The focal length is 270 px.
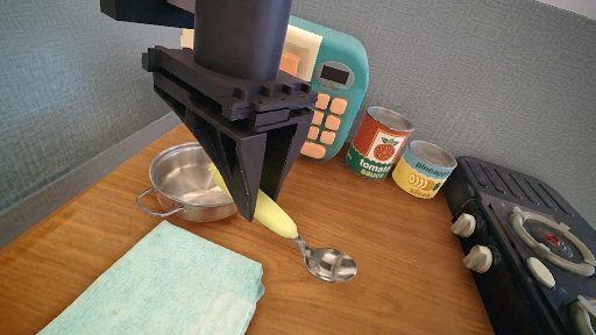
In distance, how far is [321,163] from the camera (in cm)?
38.9

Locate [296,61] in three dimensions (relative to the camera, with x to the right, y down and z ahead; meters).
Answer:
(-0.002, -0.118, 0.303)

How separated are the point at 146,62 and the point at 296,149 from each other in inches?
4.53

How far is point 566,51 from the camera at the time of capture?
0.35 m

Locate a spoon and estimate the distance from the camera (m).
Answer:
(277,219), 0.200 m

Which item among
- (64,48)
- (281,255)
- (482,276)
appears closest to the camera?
(281,255)

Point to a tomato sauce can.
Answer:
[380,125]

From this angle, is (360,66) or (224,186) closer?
(224,186)

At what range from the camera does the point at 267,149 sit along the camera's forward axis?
0.21m

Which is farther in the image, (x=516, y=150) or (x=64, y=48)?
(x=516, y=150)

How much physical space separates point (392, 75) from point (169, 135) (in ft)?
1.07

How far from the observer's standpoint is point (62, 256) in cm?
20.0

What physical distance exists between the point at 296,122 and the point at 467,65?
32.8 cm

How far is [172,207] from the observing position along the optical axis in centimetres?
24.0

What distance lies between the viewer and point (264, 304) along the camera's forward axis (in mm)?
210

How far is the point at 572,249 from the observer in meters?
0.29

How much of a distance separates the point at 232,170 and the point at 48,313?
0.14 meters

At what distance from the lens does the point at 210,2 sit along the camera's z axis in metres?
0.15

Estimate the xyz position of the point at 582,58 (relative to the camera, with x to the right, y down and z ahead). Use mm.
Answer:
(367, -140, 352)
